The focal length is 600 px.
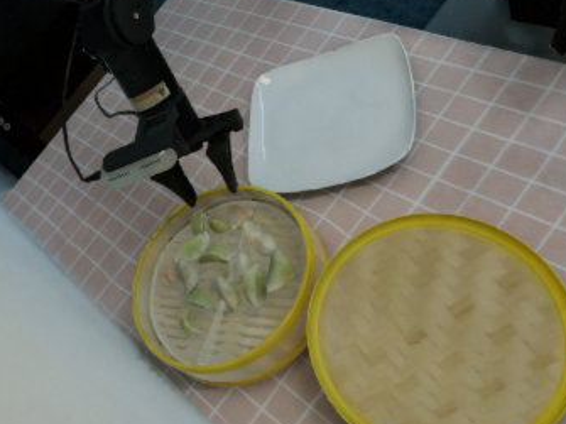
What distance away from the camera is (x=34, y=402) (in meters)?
0.360

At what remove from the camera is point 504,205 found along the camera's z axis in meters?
0.726

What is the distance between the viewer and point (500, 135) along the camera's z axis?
77.1 centimetres

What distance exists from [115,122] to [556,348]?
0.798 m

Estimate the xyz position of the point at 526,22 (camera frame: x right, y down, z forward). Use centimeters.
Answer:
(53.3, -42.3, 146.0)

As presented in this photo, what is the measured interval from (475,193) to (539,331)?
18.3 cm

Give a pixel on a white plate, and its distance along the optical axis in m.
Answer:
(337, 139), 0.854 m

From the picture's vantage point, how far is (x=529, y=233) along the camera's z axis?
698mm

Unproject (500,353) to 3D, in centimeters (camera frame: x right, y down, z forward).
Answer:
(21.3, 14.3, 63.6)

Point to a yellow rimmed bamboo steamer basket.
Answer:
[245, 367]

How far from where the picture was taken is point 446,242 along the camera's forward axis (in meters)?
0.674

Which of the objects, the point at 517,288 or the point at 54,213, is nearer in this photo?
the point at 517,288

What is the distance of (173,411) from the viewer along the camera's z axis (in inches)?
24.76

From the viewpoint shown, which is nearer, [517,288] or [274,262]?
[517,288]

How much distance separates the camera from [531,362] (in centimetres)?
62.3

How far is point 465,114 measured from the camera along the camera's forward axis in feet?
2.641

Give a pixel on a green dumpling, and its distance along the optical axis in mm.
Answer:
(257, 279), 740 mm

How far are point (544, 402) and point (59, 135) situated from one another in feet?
3.061

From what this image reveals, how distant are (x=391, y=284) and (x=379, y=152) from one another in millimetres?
211

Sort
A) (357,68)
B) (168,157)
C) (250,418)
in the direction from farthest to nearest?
1. (357,68)
2. (250,418)
3. (168,157)
